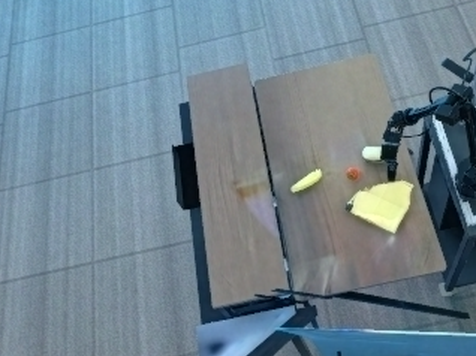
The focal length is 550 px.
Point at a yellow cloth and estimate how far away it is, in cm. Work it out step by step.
Pixel: (374, 205)
Endpoints: (363, 189), (407, 211)
Size in the image = sqrt((407 - 363)^2 + (211 - 189)^2) = 49 px
Physical size: about 14.0 cm
Depth = focal length * physical size / size in the image = 550 * 14.0 / 49 = 157.1 cm
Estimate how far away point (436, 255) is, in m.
1.539
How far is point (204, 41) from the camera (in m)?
3.042
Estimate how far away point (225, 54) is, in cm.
297.4
